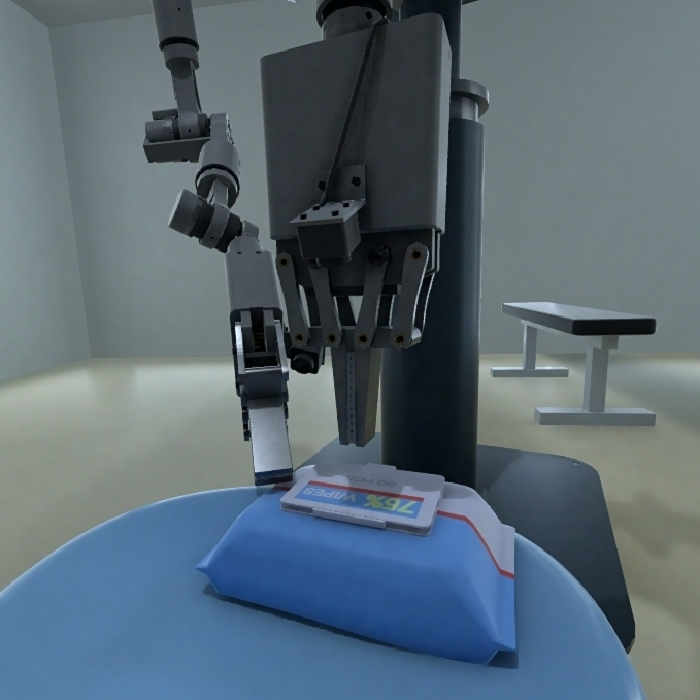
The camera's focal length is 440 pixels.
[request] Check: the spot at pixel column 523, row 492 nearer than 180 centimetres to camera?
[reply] Yes.
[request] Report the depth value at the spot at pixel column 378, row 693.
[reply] About 17.9 centimetres.
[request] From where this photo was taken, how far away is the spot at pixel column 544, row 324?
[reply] About 200.0 centimetres.
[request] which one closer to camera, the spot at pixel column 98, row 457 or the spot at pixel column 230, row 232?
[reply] The spot at pixel column 230, row 232.
